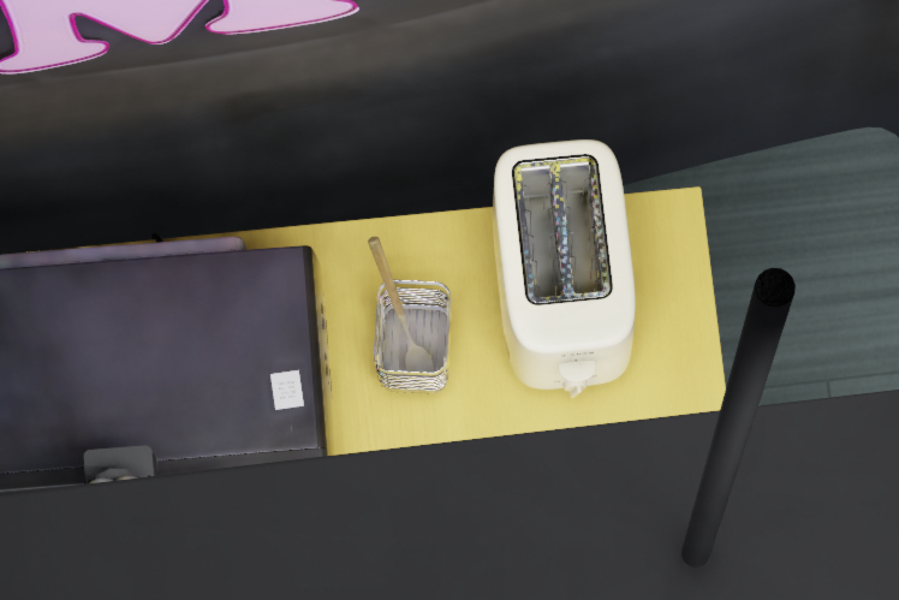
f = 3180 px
<question>Set the gripper width for the white toaster located at (x=572, y=186): how wide is it? Measure in centimetres. Round it.</question>
<answer>about 14 cm</answer>
<question>If you measured the white toaster located at (x=572, y=186) with a tape, what would you get along its longest side? Measure in centimetres. Round it.</question>
<answer>about 27 cm</answer>
<question>Estimate the camera's range to the white toaster located at (x=572, y=186). Measure in centimetres. Round it.</question>
<answer>about 337 cm</answer>
<question>What's the depth to the wooden handled utensil? Measure in centimetres. Round it.</question>
<answer>about 337 cm</answer>
